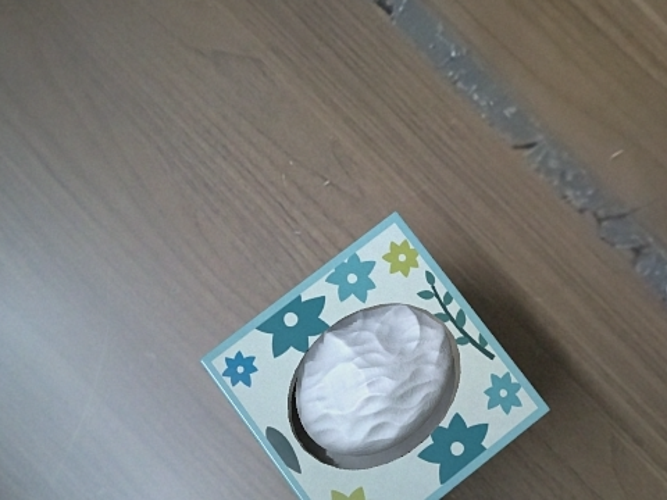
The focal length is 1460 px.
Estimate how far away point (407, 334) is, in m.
0.647
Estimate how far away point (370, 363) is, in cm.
62.4
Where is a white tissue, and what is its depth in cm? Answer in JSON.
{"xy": [338, 384], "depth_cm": 62.9}
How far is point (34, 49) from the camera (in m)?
0.789
